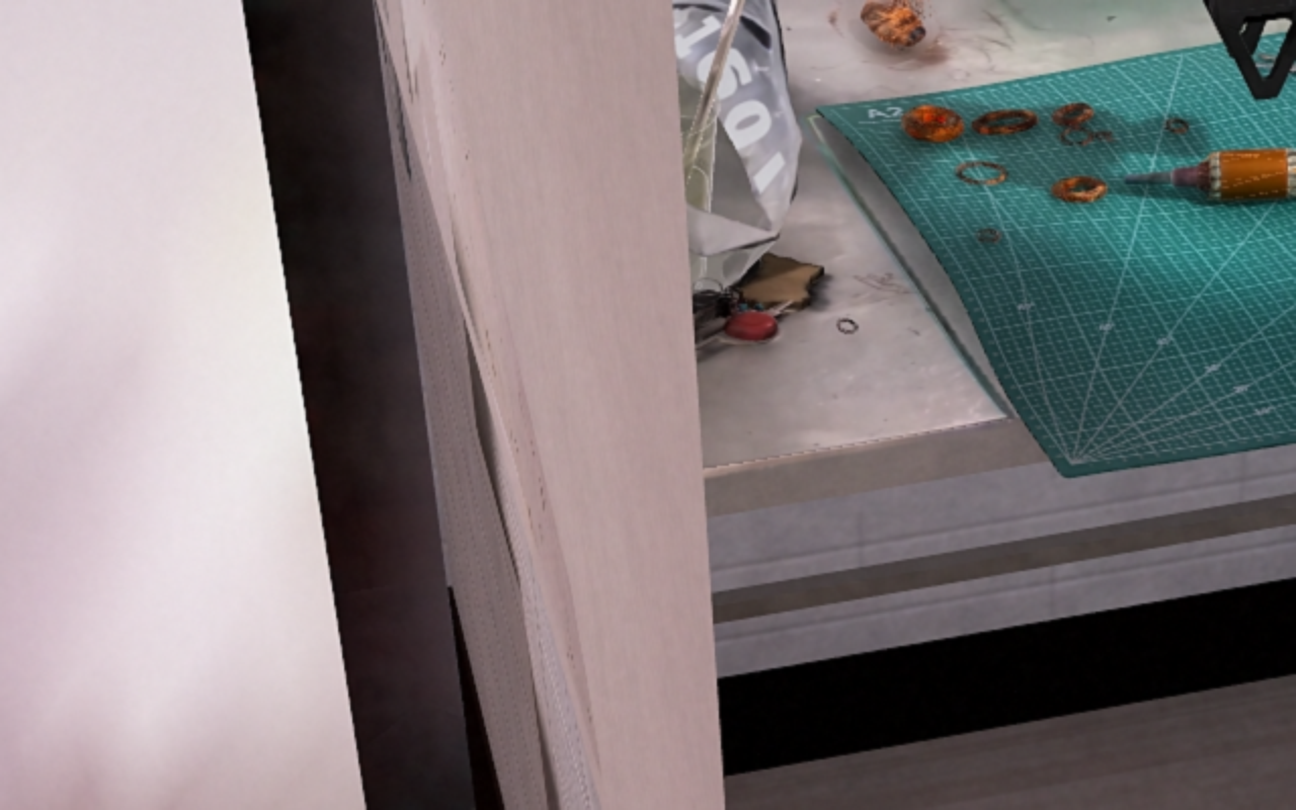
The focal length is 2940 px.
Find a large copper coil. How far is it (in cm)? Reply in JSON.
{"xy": [934, 128], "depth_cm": 195.7}
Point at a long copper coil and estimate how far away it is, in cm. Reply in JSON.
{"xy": [977, 126], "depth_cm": 197.6}
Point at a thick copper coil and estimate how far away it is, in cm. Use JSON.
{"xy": [1090, 183], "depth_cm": 190.1}
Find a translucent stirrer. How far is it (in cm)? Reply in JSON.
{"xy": [711, 90], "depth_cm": 179.8}
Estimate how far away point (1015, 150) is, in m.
1.95
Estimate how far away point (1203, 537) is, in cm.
252.1
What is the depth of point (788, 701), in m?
2.64
